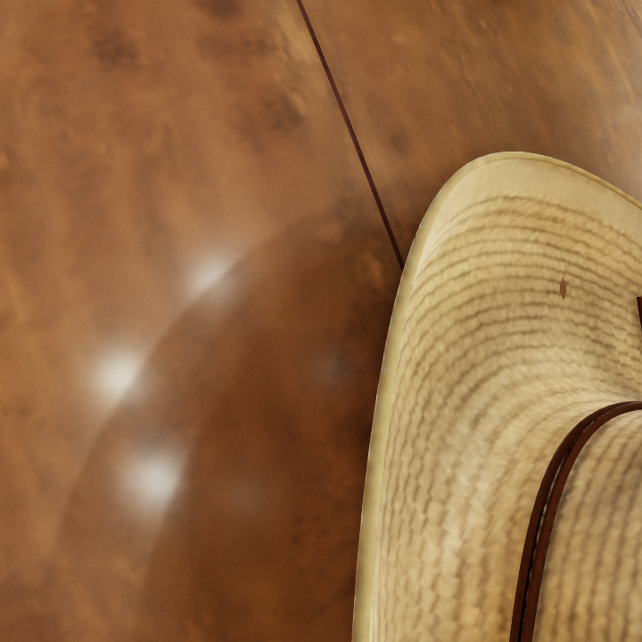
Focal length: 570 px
distance camera the spot at pixel (432, 252)
(in cm) Number only.
Answer: 14.0
Estimate how far from the lens the spot at pixel (156, 57) is. (in cm) Number only.
Answer: 13.6
Who is nearer to the camera, the spot at pixel (608, 220) or the spot at pixel (466, 442)?
Answer: spot at pixel (466, 442)
What's the z-distance of the spot at pixel (549, 604) from the camera? (in cm) Number only.
Answer: 9.9
